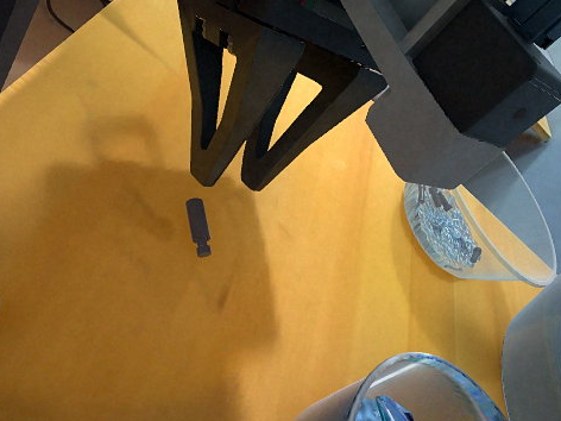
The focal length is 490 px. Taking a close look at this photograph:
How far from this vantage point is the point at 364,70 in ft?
0.648

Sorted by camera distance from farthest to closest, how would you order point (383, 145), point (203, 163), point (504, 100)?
point (203, 163) > point (383, 145) > point (504, 100)

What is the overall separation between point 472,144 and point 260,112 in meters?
0.086

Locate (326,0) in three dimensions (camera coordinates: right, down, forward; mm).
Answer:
(16, -73, 170)

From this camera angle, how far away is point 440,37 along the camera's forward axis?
5.29 inches

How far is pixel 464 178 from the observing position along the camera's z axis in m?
0.154

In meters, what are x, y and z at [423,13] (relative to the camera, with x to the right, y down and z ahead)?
(0.045, -0.061, 0.151)

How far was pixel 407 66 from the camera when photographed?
139mm

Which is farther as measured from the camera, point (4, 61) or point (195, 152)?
point (4, 61)

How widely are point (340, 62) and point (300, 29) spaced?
0.127ft

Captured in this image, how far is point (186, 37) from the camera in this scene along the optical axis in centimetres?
21.0

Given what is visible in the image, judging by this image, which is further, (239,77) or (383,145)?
(239,77)

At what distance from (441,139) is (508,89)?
20 millimetres

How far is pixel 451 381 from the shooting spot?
0.221 metres

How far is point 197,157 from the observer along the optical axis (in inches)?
8.61

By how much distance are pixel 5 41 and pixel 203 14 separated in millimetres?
294

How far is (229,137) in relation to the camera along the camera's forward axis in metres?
0.198
